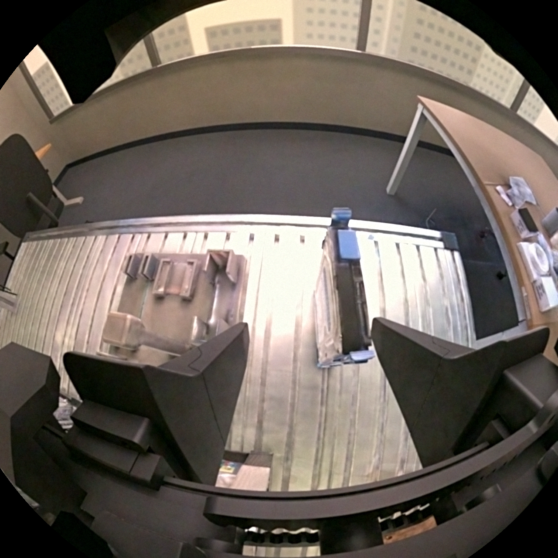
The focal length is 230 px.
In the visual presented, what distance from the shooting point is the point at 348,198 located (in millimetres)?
1455

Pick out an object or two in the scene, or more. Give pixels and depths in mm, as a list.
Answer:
- small box (515,218): 448 mm
- hard drive (336,330): 161 mm
- white round ring (540,269): 361 mm

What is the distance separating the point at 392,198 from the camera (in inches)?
57.26

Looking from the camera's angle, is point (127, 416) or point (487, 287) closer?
point (127, 416)

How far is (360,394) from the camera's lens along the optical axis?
0.26 m

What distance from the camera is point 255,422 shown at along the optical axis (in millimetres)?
256

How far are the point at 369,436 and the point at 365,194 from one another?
1.54 metres

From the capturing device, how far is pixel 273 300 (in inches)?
12.67

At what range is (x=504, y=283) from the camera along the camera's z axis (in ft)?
3.78

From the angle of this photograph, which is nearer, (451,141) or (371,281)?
(371,281)

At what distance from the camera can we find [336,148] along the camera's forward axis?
5.550 ft

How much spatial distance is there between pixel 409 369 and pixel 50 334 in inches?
22.75

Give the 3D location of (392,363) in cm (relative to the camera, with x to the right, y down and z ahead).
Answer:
(4.7, 3.5, 8.3)

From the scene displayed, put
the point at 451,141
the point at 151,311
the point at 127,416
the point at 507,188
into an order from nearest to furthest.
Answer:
the point at 127,416
the point at 151,311
the point at 507,188
the point at 451,141

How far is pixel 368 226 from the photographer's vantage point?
366 millimetres

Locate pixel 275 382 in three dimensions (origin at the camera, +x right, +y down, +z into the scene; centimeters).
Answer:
(-0.5, 13.2, 27.7)

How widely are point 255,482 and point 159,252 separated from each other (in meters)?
0.37

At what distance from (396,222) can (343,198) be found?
395 millimetres
